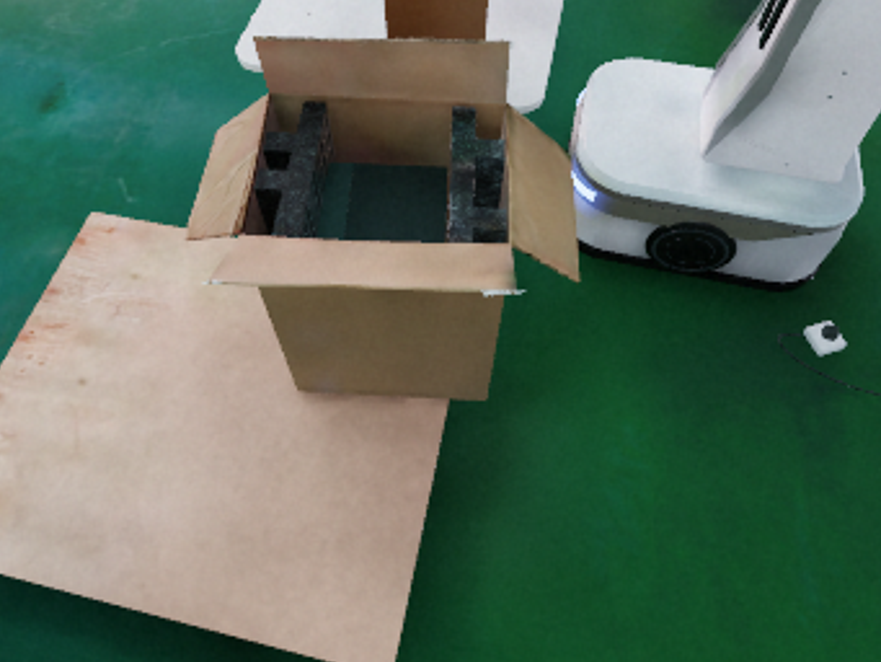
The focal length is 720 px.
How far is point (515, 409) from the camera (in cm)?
168.3
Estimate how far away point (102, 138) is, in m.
2.199
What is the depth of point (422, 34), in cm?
127.1
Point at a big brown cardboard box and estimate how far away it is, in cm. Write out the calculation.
Pixel: (409, 298)
Edge pixels: (191, 212), (575, 222)
Apparent span = √((575 − 191)² + (222 − 212)²) = 384 px
Actual span ≈ 61.8 cm
Depth = focal length × actual span / apparent span = 720 × 61.8 / 384 = 115.9 cm
